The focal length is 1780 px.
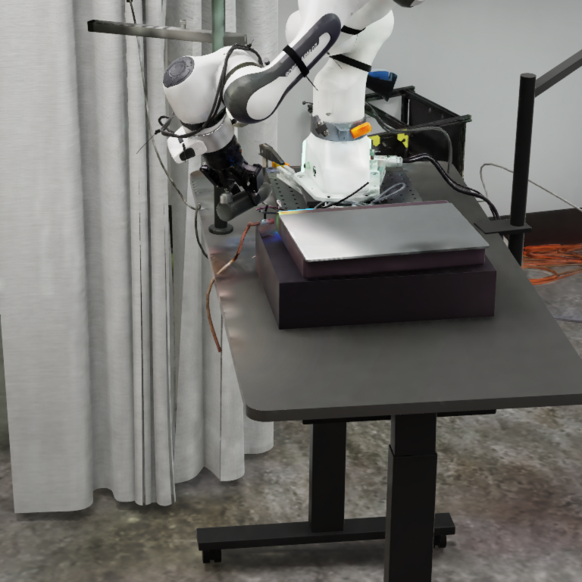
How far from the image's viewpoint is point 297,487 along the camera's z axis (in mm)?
4620

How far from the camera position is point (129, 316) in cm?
428.9

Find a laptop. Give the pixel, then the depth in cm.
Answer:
(402, 236), 325.8 cm

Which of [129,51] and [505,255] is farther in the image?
[129,51]

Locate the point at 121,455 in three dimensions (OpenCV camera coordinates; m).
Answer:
(-0.420, 0.407, 4.426)

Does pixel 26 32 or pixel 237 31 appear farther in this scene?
pixel 237 31

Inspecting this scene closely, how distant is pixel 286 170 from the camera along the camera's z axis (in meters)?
3.887

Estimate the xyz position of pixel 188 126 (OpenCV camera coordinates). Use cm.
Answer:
(-19.2, -30.7, 333.5)

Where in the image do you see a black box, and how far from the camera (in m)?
[347,305], 3.214 m

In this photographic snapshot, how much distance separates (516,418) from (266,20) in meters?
1.443

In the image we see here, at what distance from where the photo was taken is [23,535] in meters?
4.381

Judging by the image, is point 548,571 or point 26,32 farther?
point 548,571

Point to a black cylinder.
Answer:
(239,201)

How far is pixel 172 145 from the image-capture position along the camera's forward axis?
3.390 m

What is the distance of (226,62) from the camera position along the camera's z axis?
10.752ft

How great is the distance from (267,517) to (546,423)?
93.3cm

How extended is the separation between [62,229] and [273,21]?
0.702 metres

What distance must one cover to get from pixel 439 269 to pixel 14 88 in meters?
1.265

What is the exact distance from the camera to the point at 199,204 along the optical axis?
3.718 meters

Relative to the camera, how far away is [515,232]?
12.058 feet
